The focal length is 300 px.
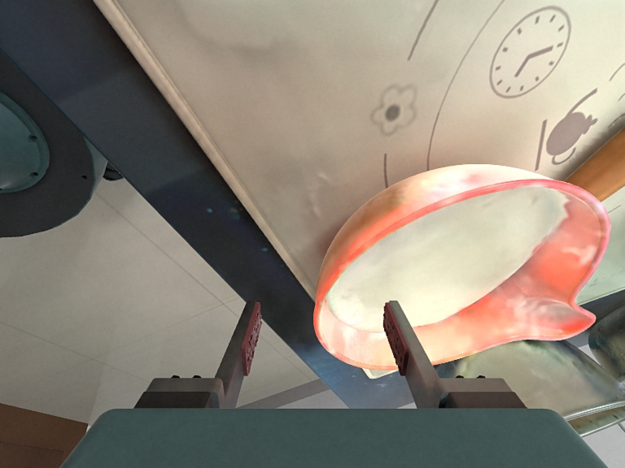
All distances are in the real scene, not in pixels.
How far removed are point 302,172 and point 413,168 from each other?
68mm

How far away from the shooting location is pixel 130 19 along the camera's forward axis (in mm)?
109

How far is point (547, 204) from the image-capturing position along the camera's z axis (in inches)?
6.72

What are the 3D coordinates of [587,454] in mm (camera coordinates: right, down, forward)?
(75, 60, 82)

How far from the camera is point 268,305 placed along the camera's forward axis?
0.832 ft

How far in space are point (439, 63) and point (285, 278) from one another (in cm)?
16.7

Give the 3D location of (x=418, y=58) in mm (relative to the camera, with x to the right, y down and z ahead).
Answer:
(49, -82, 139)

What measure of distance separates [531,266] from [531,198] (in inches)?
2.98

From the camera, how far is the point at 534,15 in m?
0.137

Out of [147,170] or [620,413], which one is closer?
[147,170]

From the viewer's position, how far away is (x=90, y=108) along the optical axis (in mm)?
128

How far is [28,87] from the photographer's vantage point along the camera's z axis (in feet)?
1.755

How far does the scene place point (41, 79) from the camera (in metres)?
0.118

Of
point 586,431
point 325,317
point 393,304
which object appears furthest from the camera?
point 586,431

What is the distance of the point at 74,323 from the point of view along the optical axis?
54.62 inches

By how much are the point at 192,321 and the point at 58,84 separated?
5.306 feet

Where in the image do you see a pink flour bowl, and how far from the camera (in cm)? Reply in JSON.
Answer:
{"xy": [481, 230], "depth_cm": 17.4}

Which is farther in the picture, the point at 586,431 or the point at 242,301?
the point at 242,301
